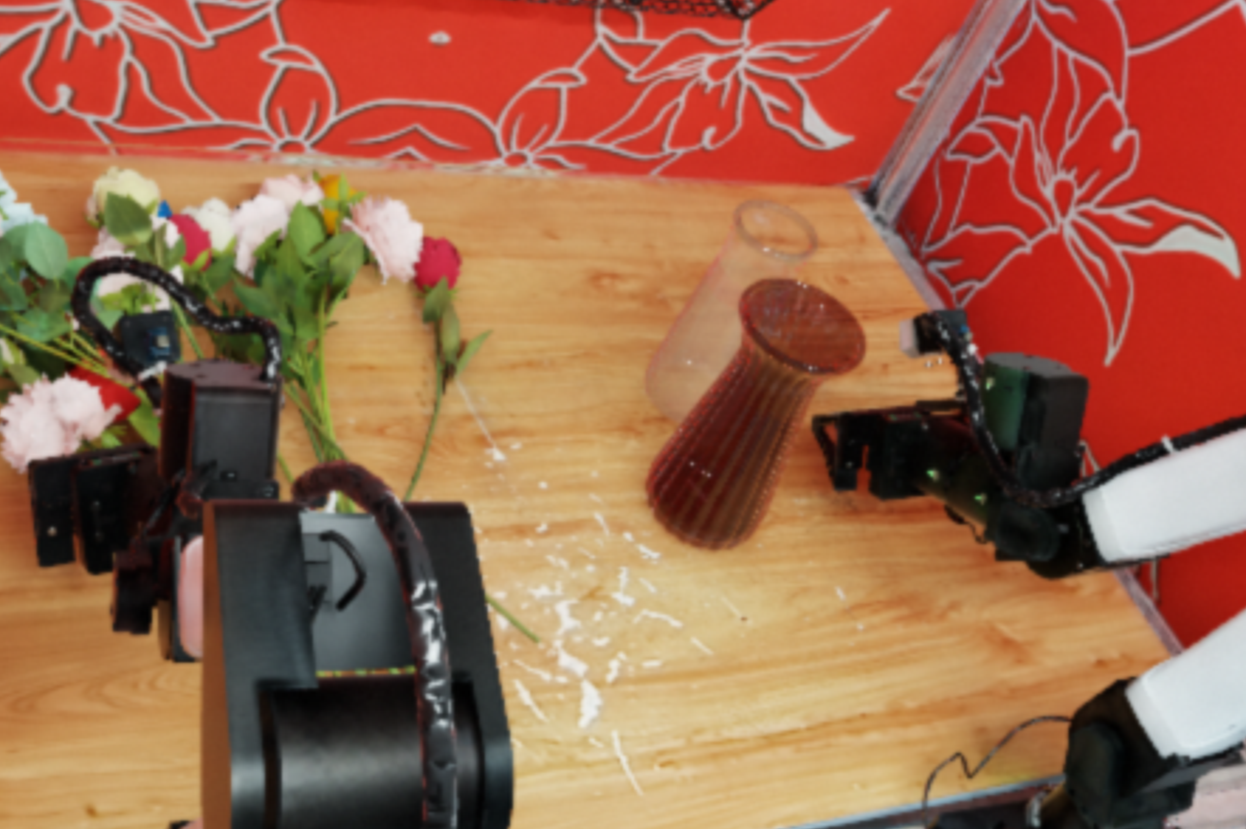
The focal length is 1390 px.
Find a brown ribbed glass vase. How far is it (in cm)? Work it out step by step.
Location: (759, 421)
Opposite edges: (686, 543), (822, 290)
Apparent span = sqrt((822 - 686)**2 + (543 - 290)**2) = 287 px
Actual span ~ 22.3 cm
Distance = focal length * actual span / apparent span = 1390 * 22.3 / 287 = 108.0 cm
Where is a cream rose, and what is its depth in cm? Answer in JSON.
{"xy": [119, 193], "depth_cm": 106.9}
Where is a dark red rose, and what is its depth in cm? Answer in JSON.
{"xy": [438, 297], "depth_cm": 120.1}
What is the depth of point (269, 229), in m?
1.157
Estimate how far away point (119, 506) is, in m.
0.806
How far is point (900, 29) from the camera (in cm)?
144.3
